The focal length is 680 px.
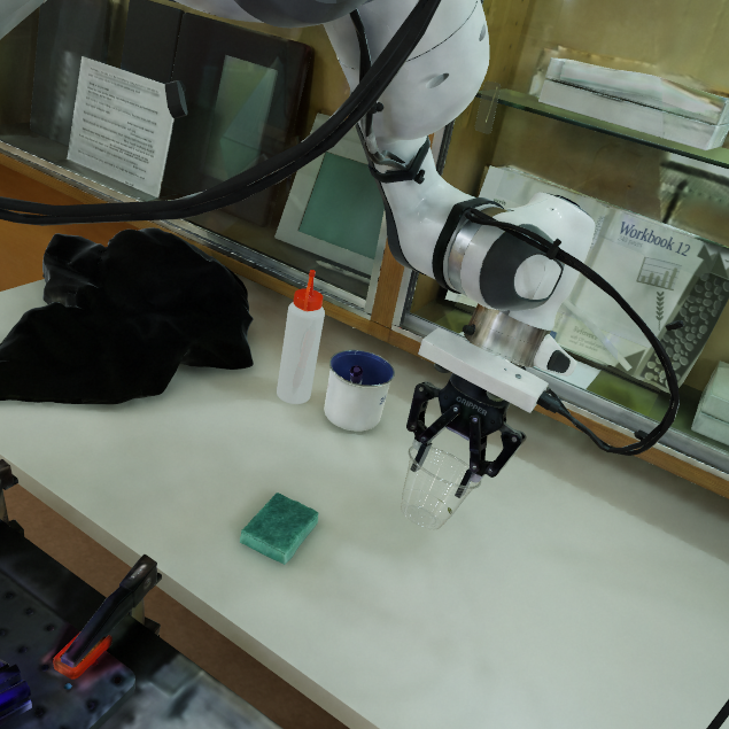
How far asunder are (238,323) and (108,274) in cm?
20.8

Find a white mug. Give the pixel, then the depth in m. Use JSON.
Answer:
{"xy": [365, 409], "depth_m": 0.985}

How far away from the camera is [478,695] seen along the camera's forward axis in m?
0.679

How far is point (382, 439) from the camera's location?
100.8cm

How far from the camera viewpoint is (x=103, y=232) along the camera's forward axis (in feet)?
5.992

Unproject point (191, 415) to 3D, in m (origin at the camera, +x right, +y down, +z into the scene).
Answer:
(-0.247, 0.072, 0.973)

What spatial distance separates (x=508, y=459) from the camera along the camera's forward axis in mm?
774

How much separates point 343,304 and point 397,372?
0.509ft

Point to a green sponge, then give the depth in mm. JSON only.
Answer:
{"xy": [260, 534], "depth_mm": 780}

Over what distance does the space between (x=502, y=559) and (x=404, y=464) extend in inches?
7.68

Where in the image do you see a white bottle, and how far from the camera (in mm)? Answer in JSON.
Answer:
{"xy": [295, 362], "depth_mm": 998}

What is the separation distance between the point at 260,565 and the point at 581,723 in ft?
1.206

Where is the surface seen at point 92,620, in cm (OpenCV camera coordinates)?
(-21.8, 20.5, 54.7)

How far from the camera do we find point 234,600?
721 millimetres

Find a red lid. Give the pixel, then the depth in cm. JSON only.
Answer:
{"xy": [302, 297], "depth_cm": 96.0}

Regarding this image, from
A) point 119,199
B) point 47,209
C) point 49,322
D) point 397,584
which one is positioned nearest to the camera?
point 47,209

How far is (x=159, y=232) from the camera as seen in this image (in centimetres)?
112.6

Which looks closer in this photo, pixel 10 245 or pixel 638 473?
pixel 638 473

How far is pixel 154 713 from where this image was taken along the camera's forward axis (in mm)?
531

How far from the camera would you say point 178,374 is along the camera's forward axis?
1052 millimetres

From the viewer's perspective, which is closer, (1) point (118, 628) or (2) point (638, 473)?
(1) point (118, 628)

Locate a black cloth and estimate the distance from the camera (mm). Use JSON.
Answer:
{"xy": [115, 338], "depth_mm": 1004}
